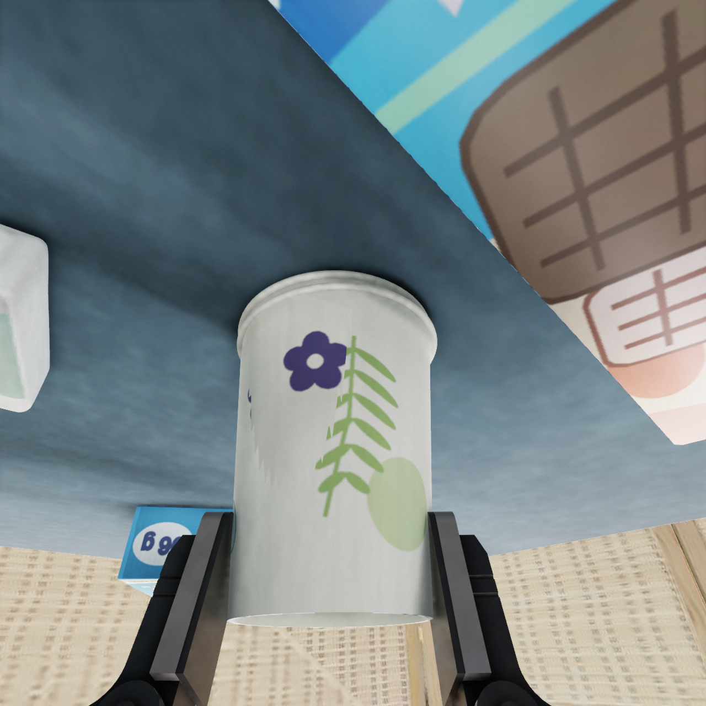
Between the point at column 681, row 661 and the point at column 304, row 381, the more distant from the lens is the point at column 681, row 661.
In camera coordinates, the white paper cup at column 286, row 365 has a depth of 11.9 centimeters.
The point at column 681, row 661 lies at a distance from the white paper cup at column 286, row 365 of about 78.8 centimeters.
The Euclidean distance from the point at column 304, row 381 to the point at column 275, row 375 measures 1.0 centimeters.
Relative to the camera, the point at column 332, row 468 sits at a depth of 10.2 centimeters.
The distance between the lens and the point at column 664, row 476 is 29.0 centimeters.
